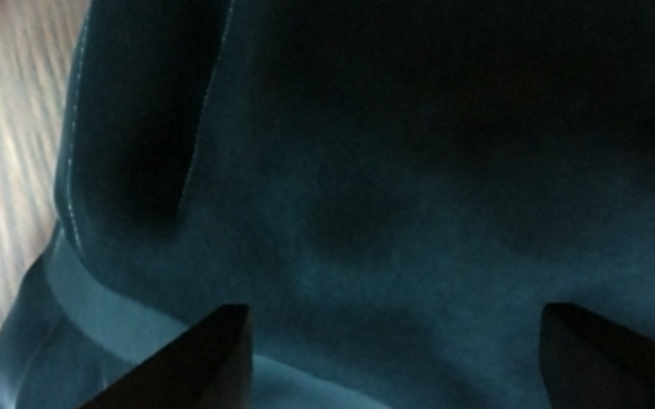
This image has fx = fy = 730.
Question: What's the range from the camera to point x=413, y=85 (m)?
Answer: roughly 0.135 meters

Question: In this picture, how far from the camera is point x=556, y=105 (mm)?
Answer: roughly 133 millimeters

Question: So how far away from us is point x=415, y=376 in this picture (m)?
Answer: roughly 0.151 meters

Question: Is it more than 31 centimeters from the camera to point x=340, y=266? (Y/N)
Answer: N

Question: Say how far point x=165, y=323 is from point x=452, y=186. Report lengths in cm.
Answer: roughly 6.2 centimeters

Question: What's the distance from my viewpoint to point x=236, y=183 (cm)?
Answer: roughly 13.7 centimeters

